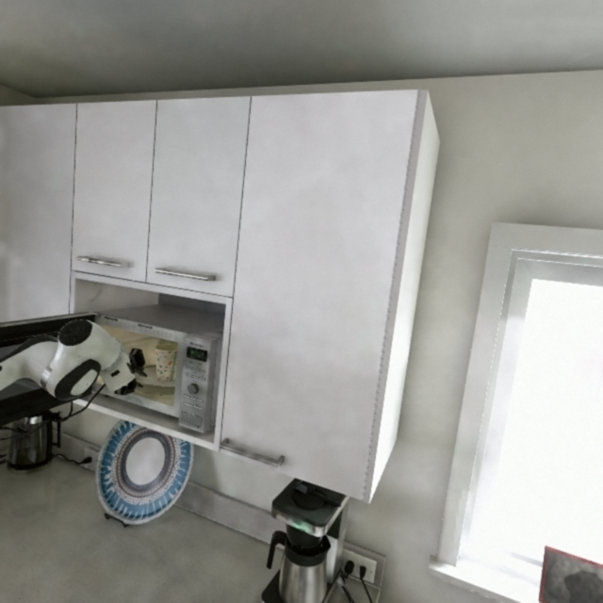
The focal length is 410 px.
Give me the range from the camera to the steel coffee carafe at (295, 580). (Unit: cm) A rough figure will do. Return JSON. -> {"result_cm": 116}
Give me the range from the camera to the cabinet door at (319, 174). (Unit: cm) A rough figure will do. Return JSON. -> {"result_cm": 93}
Give me the range from the camera to the spot at (460, 116). (Unit: cm) A rough figure will do. Return JSON. -> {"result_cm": 116}
Give me the range from the camera to the spot at (113, 452). (Unit: cm) A rough figure will do. Return JSON. -> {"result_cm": 164}
Give me the range from the camera to the spot at (430, 273). (Unit: cm) A rough figure will do. Return JSON. -> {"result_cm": 122}
